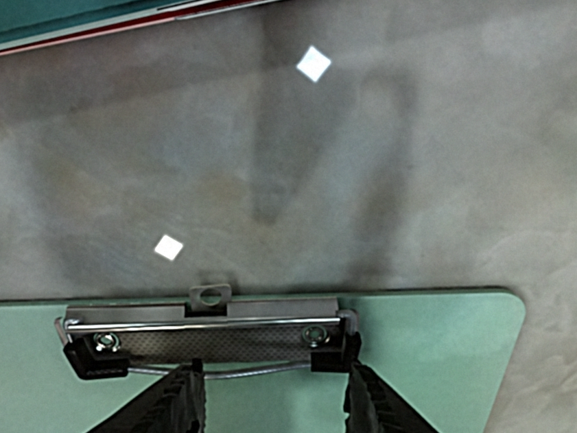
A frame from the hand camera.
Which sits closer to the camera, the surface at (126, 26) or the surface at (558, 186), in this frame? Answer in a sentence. Comparing the surface at (126, 26) with the surface at (558, 186), the nearer to the camera is the surface at (126, 26).
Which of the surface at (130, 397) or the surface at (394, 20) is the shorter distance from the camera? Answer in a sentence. Of the surface at (130, 397) and the surface at (394, 20), the one in front from the camera's view is the surface at (394, 20).
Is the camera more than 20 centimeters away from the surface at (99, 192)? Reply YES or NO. NO.
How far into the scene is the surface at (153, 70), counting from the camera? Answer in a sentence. The camera depth at the surface at (153, 70) is 9.4 centimeters.
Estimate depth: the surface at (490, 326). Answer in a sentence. The estimated depth of the surface at (490, 326) from the camera is 13.6 centimeters.
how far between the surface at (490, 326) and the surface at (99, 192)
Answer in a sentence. The real-world distance between the surface at (490, 326) and the surface at (99, 192) is approximately 13.8 centimeters.
